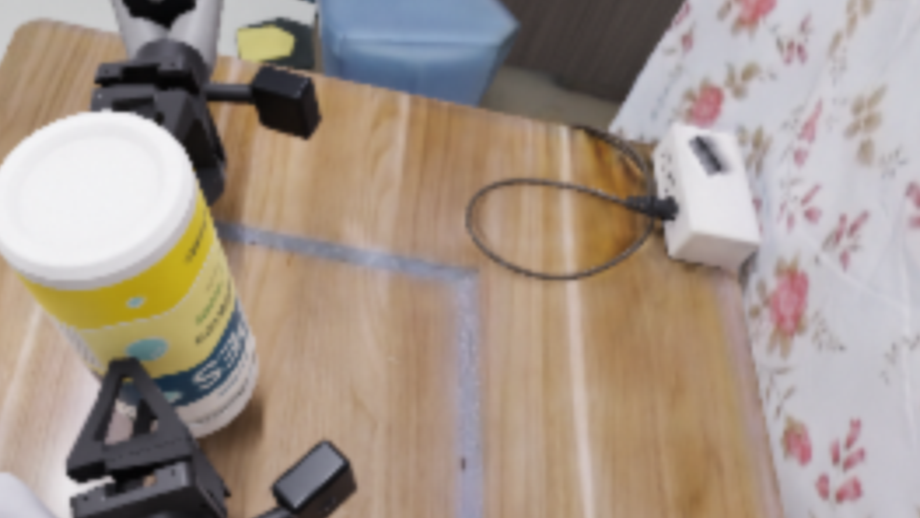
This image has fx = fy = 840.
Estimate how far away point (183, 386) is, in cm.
52.4
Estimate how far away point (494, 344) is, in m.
0.723
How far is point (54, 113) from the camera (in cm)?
76.2
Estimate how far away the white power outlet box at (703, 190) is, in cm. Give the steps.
Real size ≈ 14.9 cm
Edge pixels: (693, 126), (717, 269)
Apparent size = √((717 - 693)² + (269 - 126)²) = 145 px
Depth = focal length · real size / apparent size = 840 · 14.9 / 145 = 86.3 cm
